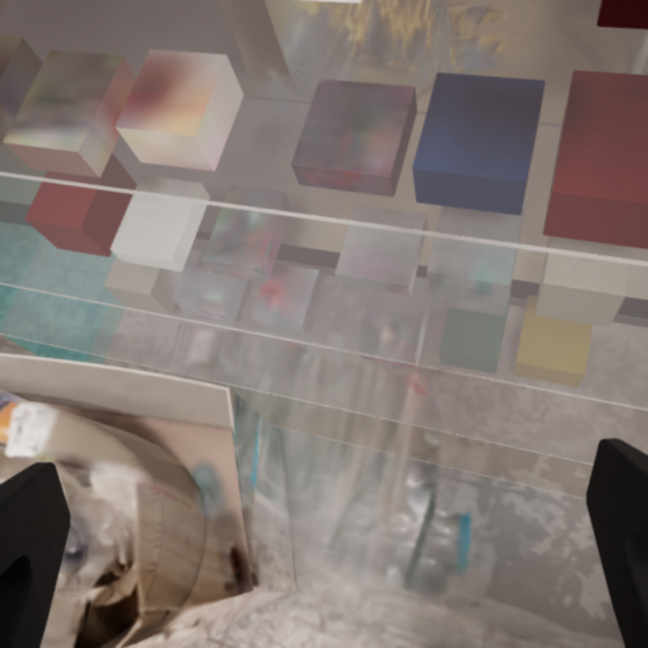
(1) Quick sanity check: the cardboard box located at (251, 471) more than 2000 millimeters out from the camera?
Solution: No
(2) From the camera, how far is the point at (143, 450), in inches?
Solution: 43.5 inches
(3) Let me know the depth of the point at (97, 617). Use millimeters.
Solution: 967 millimeters
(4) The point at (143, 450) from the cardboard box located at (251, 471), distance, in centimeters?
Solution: 23.3 centimeters
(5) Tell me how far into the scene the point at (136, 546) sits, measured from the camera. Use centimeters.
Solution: 101.2 centimeters
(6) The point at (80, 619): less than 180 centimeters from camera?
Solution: Yes
